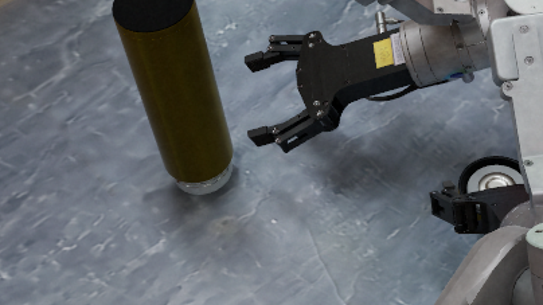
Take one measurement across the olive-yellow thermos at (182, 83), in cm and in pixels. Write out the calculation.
Real span ≈ 6.3 cm
Edges: (141, 97), (213, 73)
Span in the image = √((213 − 141)² + (97 − 73)²) = 76 px
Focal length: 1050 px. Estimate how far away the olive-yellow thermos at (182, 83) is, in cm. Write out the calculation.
Depth = focal length × real span / span in the image = 1050 × 6.3 / 76 = 87.0 cm
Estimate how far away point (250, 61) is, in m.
0.94
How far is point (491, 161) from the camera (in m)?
0.91
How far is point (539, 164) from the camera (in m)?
0.64
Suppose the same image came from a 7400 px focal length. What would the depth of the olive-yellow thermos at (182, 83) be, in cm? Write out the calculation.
Depth = focal length × real span / span in the image = 7400 × 6.3 / 76 = 613.4 cm
